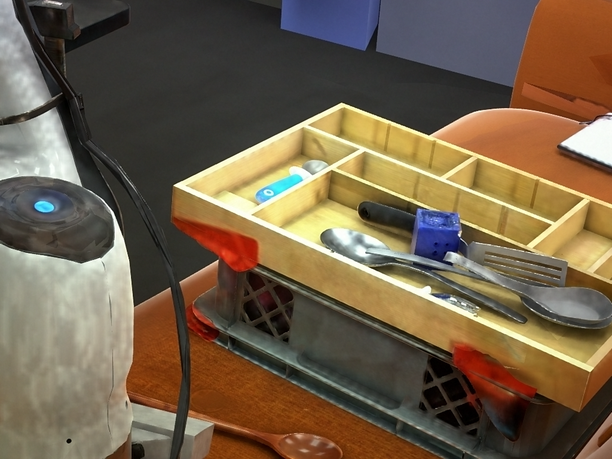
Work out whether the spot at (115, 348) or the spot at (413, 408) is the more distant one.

The spot at (413, 408).

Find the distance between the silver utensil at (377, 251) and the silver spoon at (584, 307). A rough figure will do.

8 inches.

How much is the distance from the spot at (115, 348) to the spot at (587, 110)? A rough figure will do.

58 inches.

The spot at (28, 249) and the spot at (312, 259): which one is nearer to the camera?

The spot at (28, 249).

